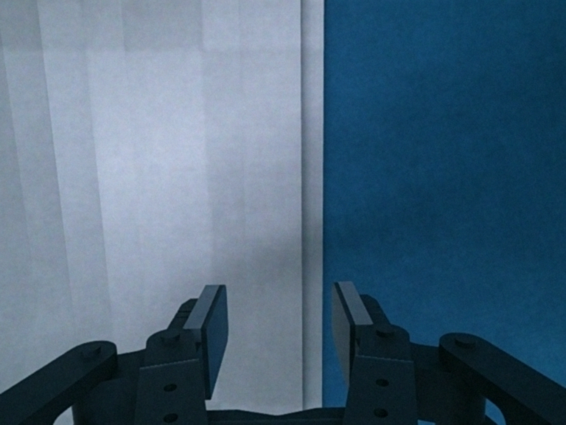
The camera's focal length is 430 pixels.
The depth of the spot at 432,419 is 105 mm.
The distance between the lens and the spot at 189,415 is 73 mm.
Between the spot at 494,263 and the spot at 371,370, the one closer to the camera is the spot at 371,370.
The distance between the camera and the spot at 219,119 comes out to 224 mm.
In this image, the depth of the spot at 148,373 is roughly 86 mm.
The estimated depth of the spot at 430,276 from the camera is 243 mm.
